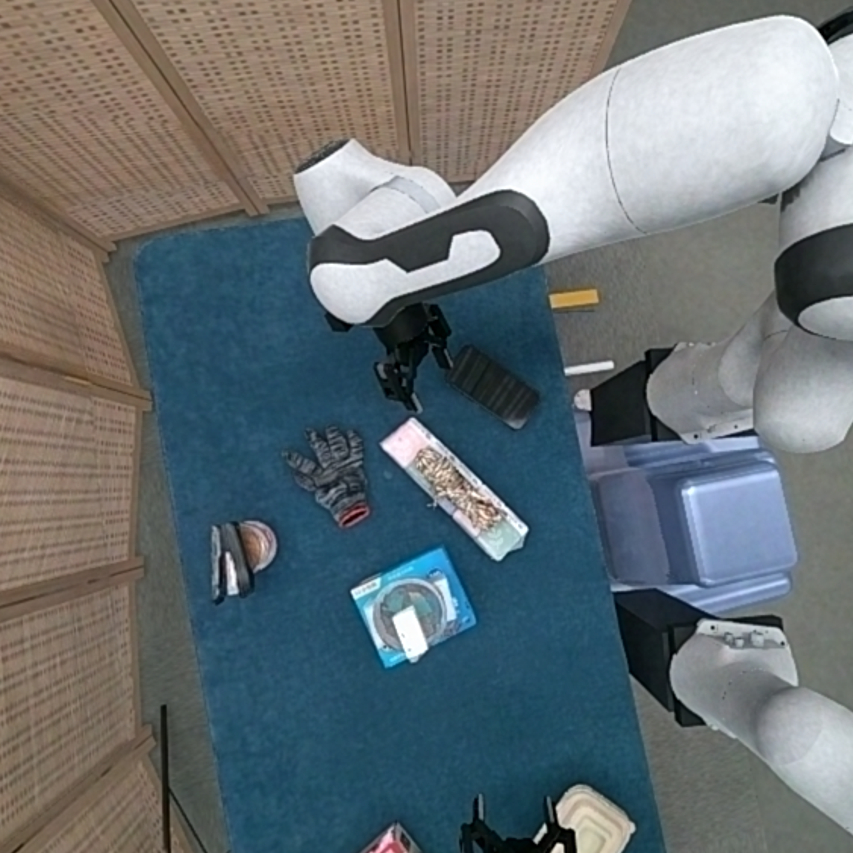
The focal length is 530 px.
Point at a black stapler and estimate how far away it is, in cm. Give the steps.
Location: (237, 555)
Edges: (230, 521), (233, 593)
Apparent size = sqrt((233 - 230)**2 + (593 - 521)**2) = 72 px
Actual size ~ 11.1 cm
Distance = focal length * actual size / apparent size = 530 * 11.1 / 72 = 81.7 cm
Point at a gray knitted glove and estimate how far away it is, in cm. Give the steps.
Location: (347, 494)
Edges: (306, 437), (366, 497)
Apparent size = sqrt((366 - 306)**2 + (497 - 437)**2) = 85 px
Actual size ~ 14.5 cm
Distance = focal length * actual size / apparent size = 530 * 14.5 / 85 = 90.4 cm
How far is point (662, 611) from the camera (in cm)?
109.4
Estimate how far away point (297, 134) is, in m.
1.357
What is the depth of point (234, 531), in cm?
81.0
